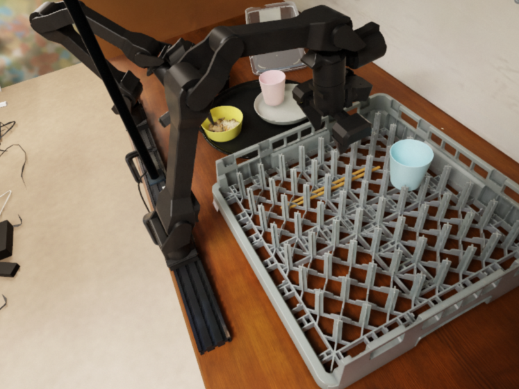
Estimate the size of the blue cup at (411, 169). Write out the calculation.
Real size ≈ 10.3 cm
Endpoints: (411, 139), (411, 190)
Size in the image = 190 - 139 = 51 px
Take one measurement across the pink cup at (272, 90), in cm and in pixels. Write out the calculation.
Real size ≈ 10.5 cm
Endpoints: (272, 69), (272, 105)
Size in the image = 105 - 69 = 36 px
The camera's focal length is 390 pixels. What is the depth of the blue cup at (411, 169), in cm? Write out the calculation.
Distance = focal length × real size / size in the image = 390 × 10.3 / 51 = 78.8 cm
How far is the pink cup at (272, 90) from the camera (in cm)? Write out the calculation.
Distance = focal length × real size / size in the image = 390 × 10.5 / 36 = 113.8 cm
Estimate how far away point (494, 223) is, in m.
0.751
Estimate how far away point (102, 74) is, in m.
0.753
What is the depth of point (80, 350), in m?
1.481
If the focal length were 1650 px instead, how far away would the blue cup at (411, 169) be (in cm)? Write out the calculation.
Distance = focal length × real size / size in the image = 1650 × 10.3 / 51 = 333.2 cm
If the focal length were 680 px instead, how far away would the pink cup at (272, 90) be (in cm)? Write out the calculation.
Distance = focal length × real size / size in the image = 680 × 10.5 / 36 = 198.3 cm
